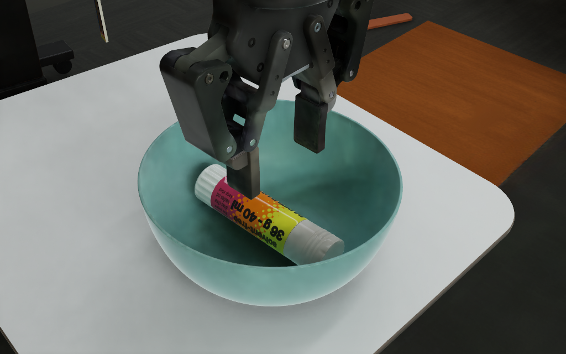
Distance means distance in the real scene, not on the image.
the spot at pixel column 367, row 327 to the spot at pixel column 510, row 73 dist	1.69 metres.
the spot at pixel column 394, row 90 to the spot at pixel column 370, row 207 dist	1.41 metres.
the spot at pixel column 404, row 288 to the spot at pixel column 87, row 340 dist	0.21 metres.
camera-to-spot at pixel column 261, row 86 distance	0.33 metres.
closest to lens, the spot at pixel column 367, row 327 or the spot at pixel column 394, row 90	The spot at pixel column 367, row 327.
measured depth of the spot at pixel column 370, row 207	0.45 metres.
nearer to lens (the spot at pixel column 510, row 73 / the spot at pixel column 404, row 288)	The spot at pixel column 404, row 288.
